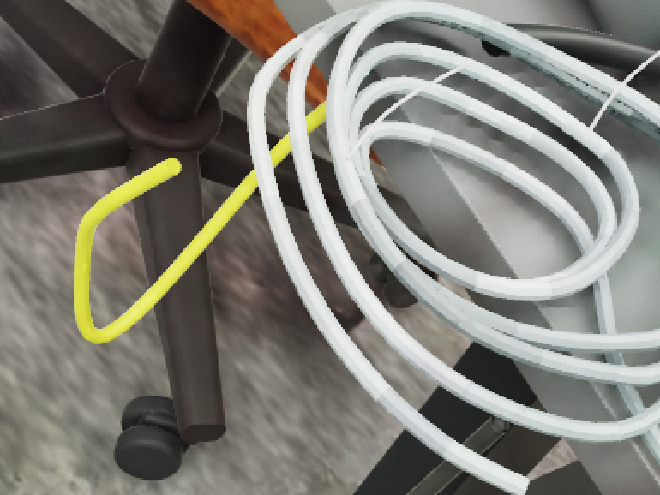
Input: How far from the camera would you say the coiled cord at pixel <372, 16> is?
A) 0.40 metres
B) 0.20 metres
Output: A)
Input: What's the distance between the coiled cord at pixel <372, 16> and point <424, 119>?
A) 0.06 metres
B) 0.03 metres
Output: B)
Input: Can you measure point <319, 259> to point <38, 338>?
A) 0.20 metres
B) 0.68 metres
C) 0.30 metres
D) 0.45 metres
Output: C)
